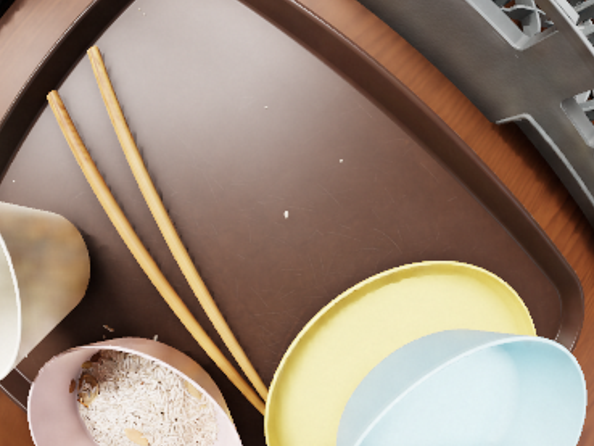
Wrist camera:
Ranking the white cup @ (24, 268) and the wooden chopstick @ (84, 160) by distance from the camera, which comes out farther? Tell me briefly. The wooden chopstick is farther.
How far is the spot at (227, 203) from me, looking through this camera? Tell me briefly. Looks like 0.187 meters.
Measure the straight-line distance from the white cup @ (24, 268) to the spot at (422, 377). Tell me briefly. Straight line: 0.141 meters.
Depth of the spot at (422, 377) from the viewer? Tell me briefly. Somewhere near 0.096 meters.
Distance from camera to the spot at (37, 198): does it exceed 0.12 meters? Yes
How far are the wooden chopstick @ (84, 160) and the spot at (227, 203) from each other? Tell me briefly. approx 0.085 meters
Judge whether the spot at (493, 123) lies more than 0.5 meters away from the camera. No
